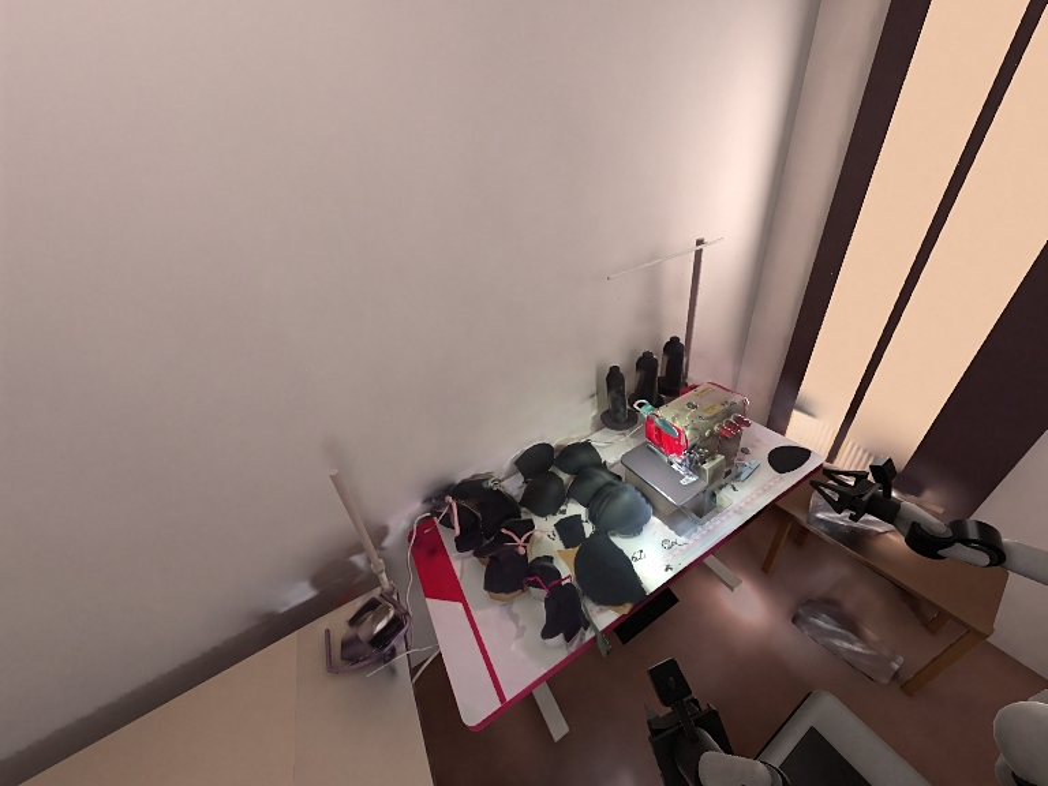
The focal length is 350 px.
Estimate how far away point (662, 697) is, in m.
0.460
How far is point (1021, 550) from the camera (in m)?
0.596
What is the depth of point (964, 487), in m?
1.132
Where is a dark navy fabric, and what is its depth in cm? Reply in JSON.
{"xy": [598, 581], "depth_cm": 85.0}
